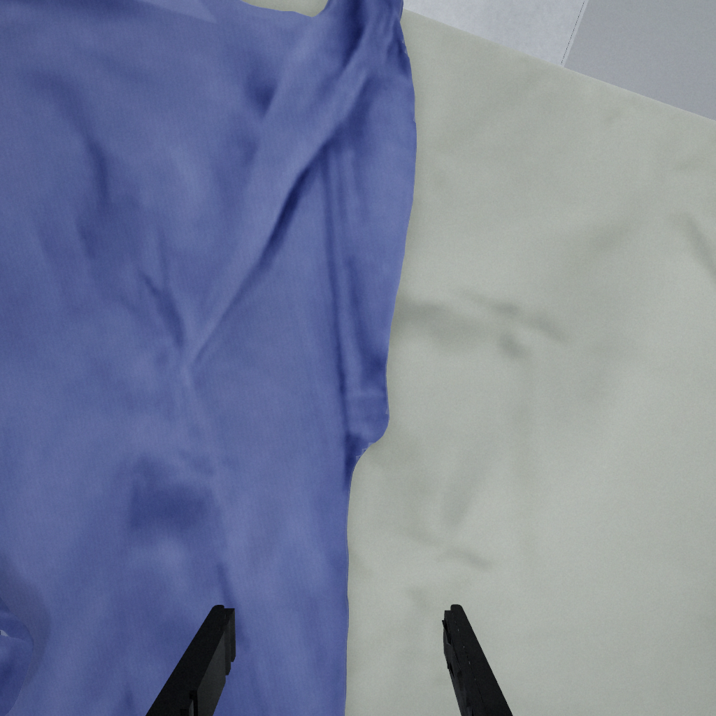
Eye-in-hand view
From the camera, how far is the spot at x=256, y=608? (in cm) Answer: 12.6 cm
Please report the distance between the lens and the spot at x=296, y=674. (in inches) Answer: 5.0 in
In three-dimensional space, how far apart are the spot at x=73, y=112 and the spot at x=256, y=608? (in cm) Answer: 19.7 cm
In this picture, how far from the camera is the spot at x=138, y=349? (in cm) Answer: 12.3 cm
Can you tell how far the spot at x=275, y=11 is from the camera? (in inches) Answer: 4.6 in
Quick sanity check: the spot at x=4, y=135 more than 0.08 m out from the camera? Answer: Yes
